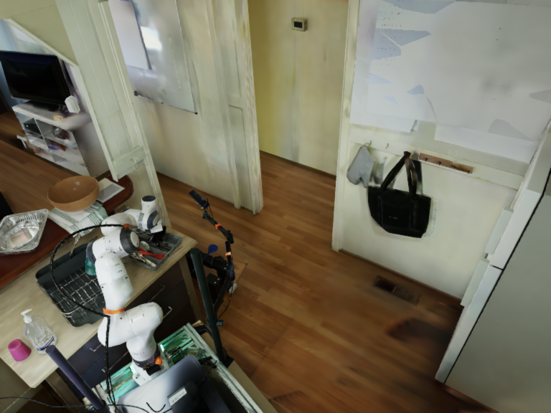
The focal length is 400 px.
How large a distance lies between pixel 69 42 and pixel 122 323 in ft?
4.878

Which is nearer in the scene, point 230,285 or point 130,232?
point 130,232

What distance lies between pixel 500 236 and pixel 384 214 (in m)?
1.154

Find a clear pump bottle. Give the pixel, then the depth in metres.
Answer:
(39, 340), 1.794 metres

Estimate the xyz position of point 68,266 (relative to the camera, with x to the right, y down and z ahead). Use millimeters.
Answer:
(-1098, 318, 2117)

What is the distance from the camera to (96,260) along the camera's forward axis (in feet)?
5.152

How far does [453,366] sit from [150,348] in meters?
1.801

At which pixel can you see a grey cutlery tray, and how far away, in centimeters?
(175, 239), 238.3 centimeters

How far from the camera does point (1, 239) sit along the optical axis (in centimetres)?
216.6

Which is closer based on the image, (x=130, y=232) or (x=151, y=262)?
(x=130, y=232)

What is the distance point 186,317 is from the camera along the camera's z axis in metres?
2.655

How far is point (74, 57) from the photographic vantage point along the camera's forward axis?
2.123m

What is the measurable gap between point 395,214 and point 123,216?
73.22 inches

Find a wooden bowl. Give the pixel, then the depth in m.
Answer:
(67, 196), 2.442 m

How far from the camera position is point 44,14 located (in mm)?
1932

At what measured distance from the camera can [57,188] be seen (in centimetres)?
240.2

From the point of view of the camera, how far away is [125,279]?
62.44 inches

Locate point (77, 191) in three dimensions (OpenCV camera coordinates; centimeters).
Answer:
(-122.5, -9.6, 247.4)

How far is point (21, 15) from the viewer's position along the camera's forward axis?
6.074ft

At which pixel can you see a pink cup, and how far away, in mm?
(16, 347), 1800 mm

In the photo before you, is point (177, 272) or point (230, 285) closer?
point (177, 272)
